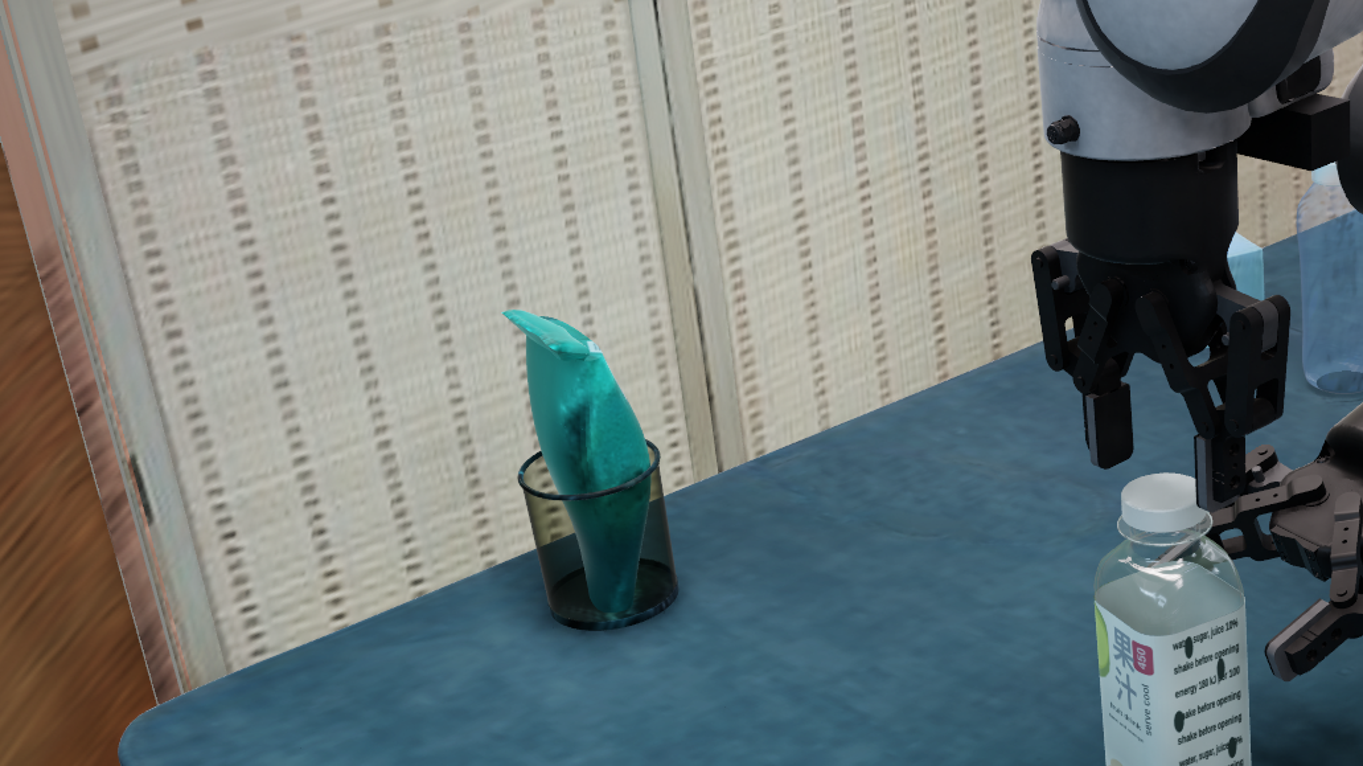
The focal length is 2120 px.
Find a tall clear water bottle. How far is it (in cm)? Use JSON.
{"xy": [1335, 357], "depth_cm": 146.3}
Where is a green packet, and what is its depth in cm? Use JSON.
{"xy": [562, 361], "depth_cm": 125.4}
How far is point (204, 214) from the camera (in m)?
1.282
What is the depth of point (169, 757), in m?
1.223
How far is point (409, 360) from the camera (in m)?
1.420
